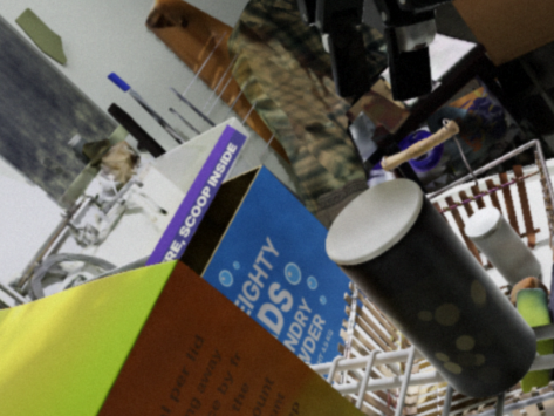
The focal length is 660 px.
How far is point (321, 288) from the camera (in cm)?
86.6
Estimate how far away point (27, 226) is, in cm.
212.3
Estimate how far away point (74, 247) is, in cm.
222.0
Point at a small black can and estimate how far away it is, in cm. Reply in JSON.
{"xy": [380, 247], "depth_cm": 22.4}
